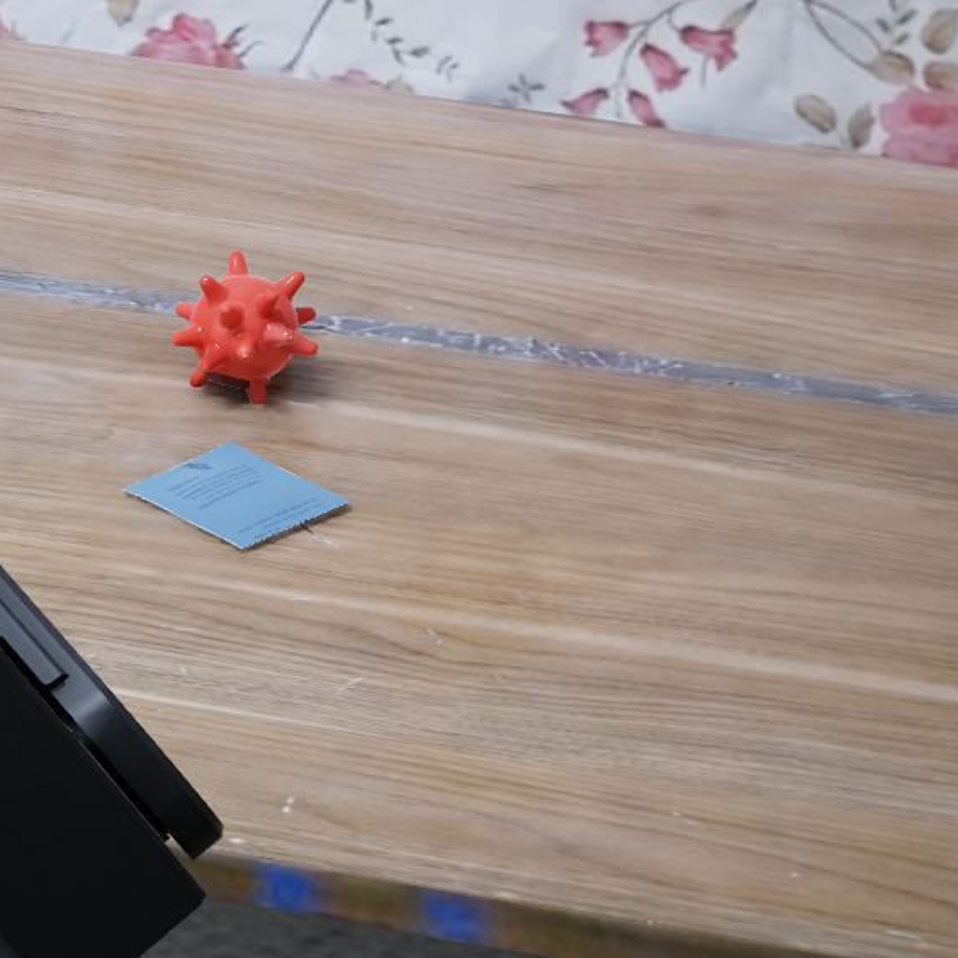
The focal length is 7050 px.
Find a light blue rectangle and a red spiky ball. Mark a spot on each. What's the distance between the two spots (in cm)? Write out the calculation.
Light blue rectangle: at (197, 488), depth ≈ 310.6 cm
Red spiky ball: at (240, 347), depth ≈ 316.4 cm
Difference across the image ≈ 6.7 cm
Depth difference = 316.4 - 310.6 = 5.8 cm
Distance = √(difference across the image² + depth difference²) = √(6.7² + 5.8²) = 8.9 cm
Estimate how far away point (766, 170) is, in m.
3.42
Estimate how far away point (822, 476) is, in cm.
313.5
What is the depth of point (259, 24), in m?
3.51
